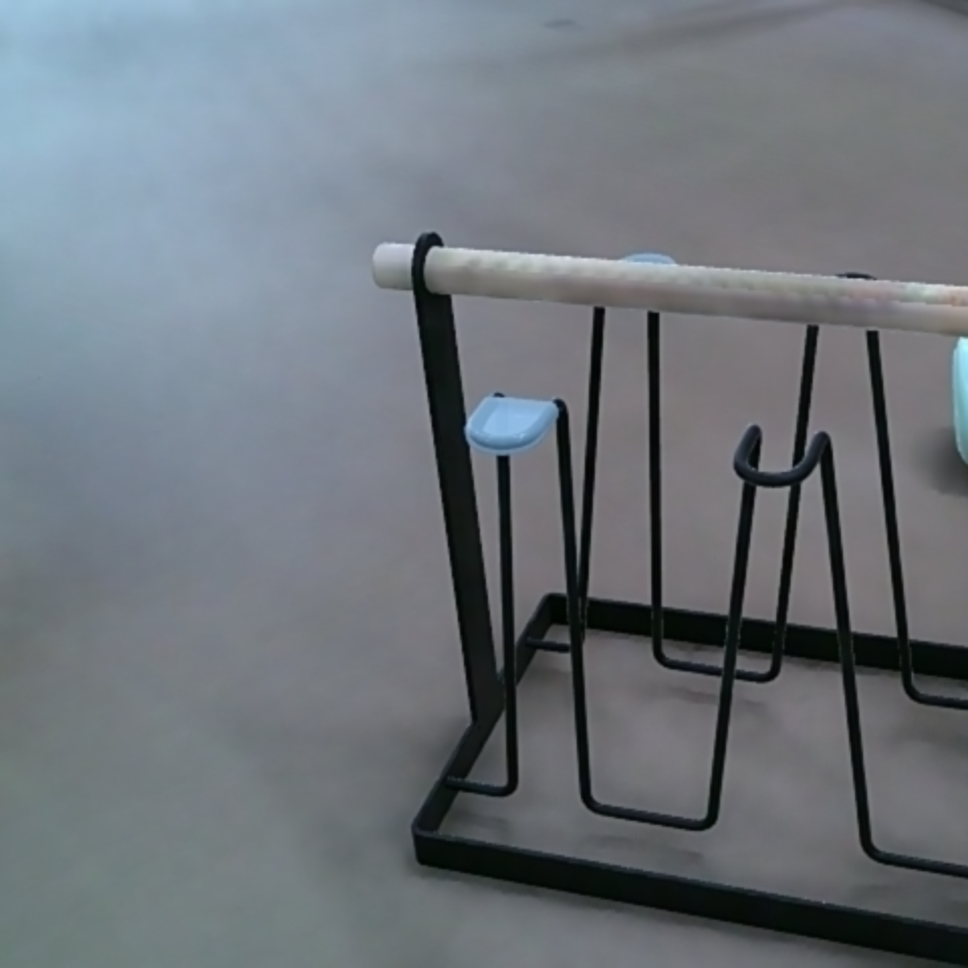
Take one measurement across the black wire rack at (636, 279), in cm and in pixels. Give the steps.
Actual size ≈ 18.7 cm
Edge pixels: (766, 929), (813, 276)
Size in pixels = √((813 − 766)² + (929 − 276)²) = 655 px
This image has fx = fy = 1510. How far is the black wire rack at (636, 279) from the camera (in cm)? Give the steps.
Distance from the camera = focal length × actual size / size in pixels = 1510 × 18.7 / 655 = 43.1 cm
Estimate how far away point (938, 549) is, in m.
0.60
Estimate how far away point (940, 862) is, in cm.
44.2
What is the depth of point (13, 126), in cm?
114.0
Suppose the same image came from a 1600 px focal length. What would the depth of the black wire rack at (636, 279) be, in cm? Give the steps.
Distance from the camera = focal length × actual size / size in pixels = 1600 × 18.7 / 655 = 45.7 cm
